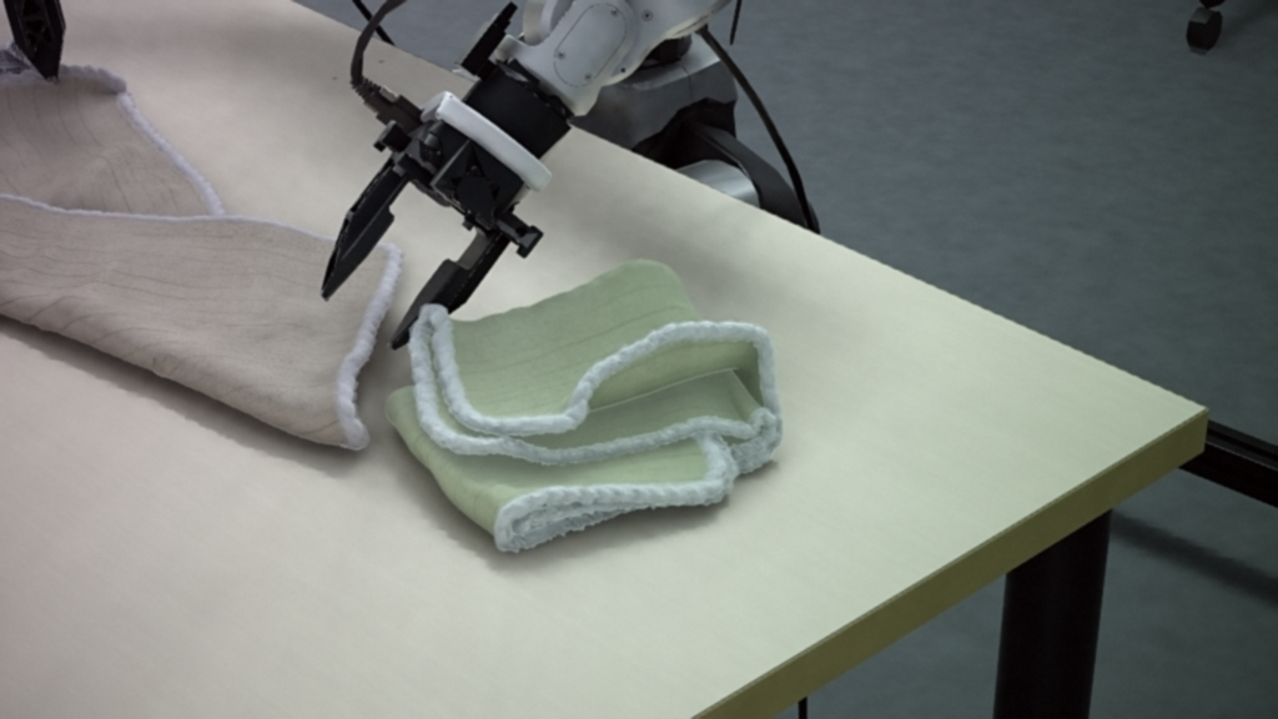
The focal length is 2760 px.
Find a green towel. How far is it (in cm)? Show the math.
Location: (511, 413)
Endpoints: (405, 442), (776, 362)
Span in the image = √((776 − 405)² + (442 − 362)²) = 380 px
Physical span ≈ 17.7 cm
Distance from the camera = focal length × physical span / span in the image = 2760 × 17.7 / 380 = 128.6 cm
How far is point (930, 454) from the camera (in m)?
1.308
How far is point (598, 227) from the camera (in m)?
1.511
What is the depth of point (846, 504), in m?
1.269
